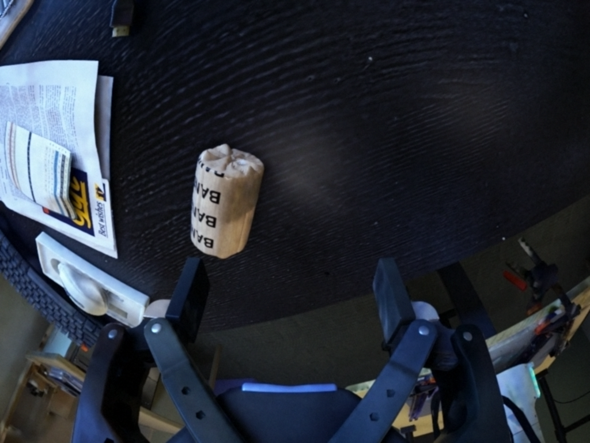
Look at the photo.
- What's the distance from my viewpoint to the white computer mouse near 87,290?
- 271mm
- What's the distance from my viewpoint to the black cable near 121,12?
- 119mm
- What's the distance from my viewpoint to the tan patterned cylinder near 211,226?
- 185mm
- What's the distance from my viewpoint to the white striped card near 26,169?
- 192mm
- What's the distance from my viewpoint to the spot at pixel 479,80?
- 155mm
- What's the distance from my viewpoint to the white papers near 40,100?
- 156mm
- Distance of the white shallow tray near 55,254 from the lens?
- 265mm
